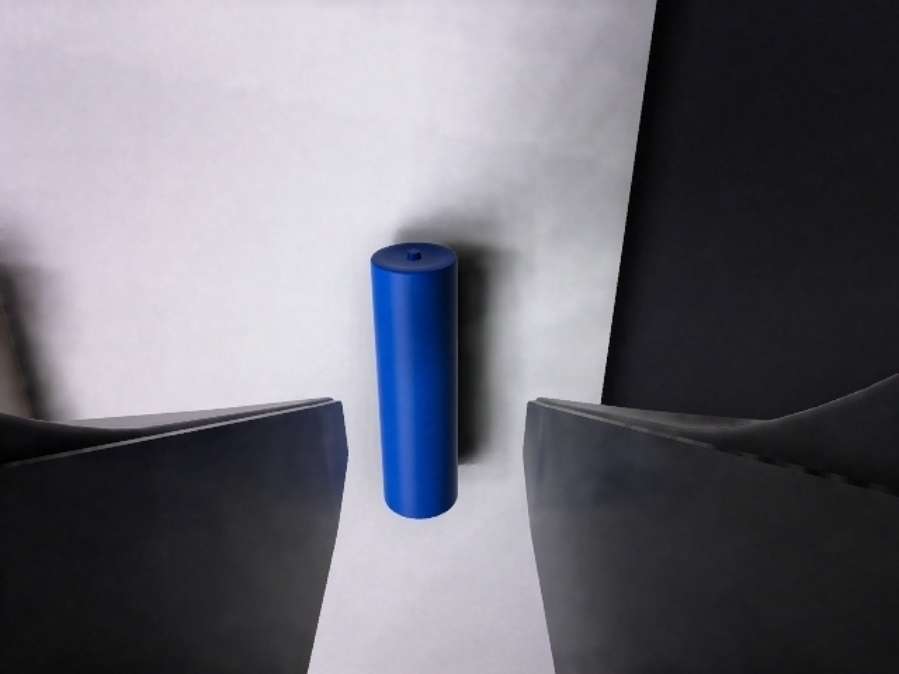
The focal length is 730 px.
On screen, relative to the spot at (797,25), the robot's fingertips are lower.
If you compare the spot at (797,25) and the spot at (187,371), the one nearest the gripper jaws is the spot at (187,371).
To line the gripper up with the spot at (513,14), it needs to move 12 mm to the right.
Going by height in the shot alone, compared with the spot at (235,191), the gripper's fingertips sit lower.
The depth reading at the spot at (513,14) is 109 mm.
